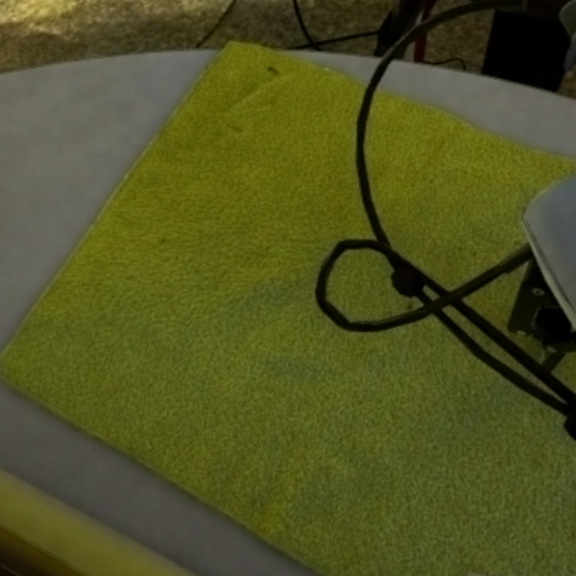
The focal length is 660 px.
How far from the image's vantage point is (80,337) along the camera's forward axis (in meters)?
0.43

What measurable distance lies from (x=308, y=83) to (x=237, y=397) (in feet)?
0.83

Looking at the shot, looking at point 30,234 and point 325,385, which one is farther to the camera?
point 30,234

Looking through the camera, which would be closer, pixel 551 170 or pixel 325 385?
pixel 325 385

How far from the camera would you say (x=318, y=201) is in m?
0.46

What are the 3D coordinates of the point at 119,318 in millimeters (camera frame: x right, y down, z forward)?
(-109, 20, 428)

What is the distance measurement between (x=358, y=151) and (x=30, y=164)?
280mm

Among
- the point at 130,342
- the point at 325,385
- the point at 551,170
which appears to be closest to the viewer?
the point at 325,385

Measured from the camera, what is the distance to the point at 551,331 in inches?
13.29

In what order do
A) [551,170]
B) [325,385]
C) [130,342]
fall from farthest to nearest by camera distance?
1. [551,170]
2. [130,342]
3. [325,385]

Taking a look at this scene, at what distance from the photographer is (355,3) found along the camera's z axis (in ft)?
5.18

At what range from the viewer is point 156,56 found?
1.771 feet

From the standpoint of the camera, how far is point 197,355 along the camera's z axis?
1.353 feet

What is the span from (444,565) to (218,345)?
0.18 m

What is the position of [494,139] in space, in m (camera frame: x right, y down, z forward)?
(0.146, -0.106, 0.466)

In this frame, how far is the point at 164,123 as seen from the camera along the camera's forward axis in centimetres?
50.6

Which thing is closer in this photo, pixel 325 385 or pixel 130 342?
pixel 325 385

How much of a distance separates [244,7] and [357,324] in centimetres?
146.4

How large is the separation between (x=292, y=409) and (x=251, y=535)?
0.07m

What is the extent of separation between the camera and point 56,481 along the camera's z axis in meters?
0.39

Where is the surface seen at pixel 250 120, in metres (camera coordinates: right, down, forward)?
(-0.028, -0.126, 0.495)

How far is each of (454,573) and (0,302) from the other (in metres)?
0.33

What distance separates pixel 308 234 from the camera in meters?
0.45
